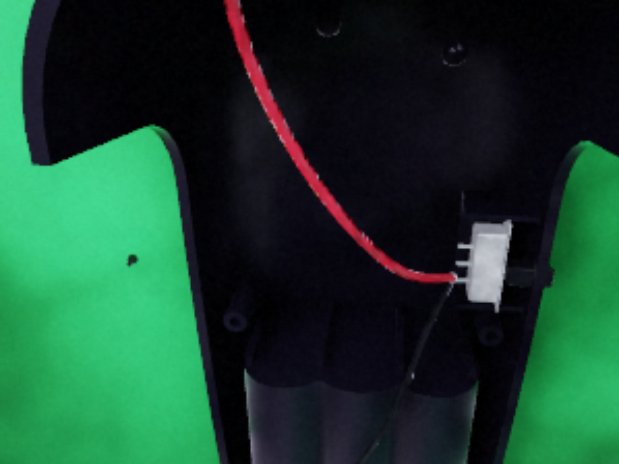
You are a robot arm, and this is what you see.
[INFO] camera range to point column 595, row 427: 12.5cm
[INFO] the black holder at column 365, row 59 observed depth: 8.4cm
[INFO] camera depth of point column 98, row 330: 12.1cm
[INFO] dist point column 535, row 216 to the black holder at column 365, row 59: 3.9cm
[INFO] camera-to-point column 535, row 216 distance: 7.5cm
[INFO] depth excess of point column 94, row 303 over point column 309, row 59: 3.4cm
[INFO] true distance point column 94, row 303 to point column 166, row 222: 2.7cm
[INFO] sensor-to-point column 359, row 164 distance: 9.4cm
